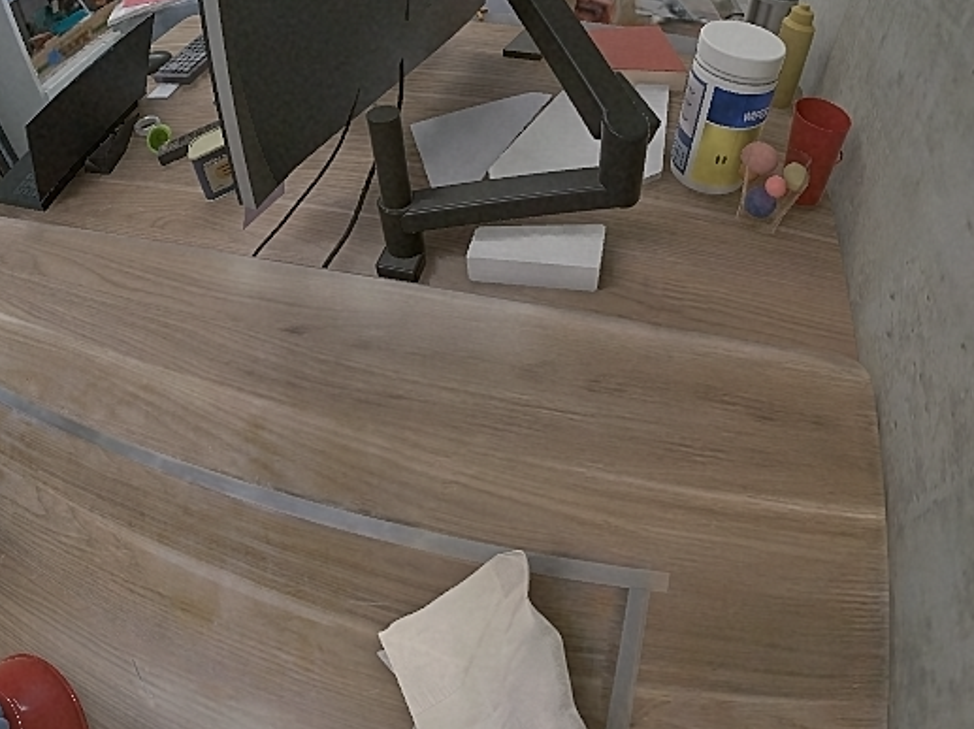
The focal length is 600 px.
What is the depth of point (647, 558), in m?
0.448
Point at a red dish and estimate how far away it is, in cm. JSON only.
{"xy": [38, 718], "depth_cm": 26.2}
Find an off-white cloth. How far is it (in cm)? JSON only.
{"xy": [485, 664], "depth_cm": 35.8}
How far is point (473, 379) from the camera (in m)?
0.541
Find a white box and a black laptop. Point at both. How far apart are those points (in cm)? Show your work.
White box: pixel (524, 264), depth: about 63.6 cm
Black laptop: pixel (95, 113), depth: about 75.2 cm
Offset in the image plane: about 83.3 cm
Depth offset = 75.2 - 63.6 = 11.6 cm
Total distance = sqrt(offset in the image plane^2 + depth offset^2) = sqrt(83.3^2 + 11.6^2) = 84.1 cm
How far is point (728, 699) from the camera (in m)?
0.379
